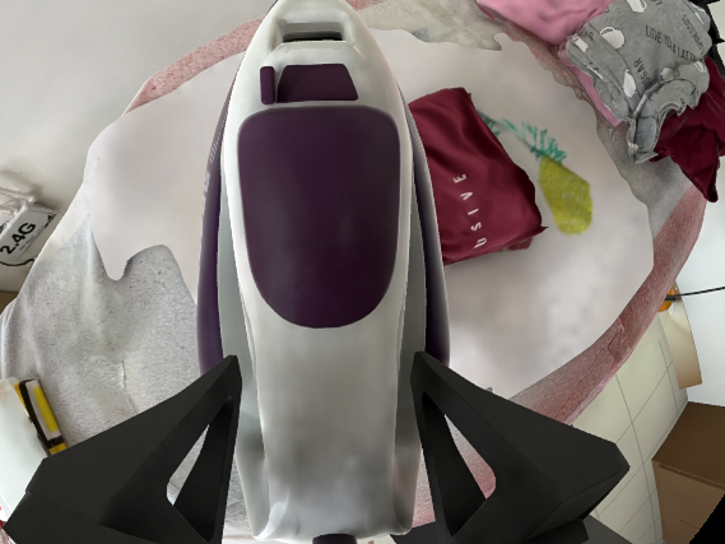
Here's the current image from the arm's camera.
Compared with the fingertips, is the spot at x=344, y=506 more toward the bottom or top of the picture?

bottom

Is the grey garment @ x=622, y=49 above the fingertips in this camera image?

yes

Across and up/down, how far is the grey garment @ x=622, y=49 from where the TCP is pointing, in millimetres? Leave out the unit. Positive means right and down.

[339, -202]

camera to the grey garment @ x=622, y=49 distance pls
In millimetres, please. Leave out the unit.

215

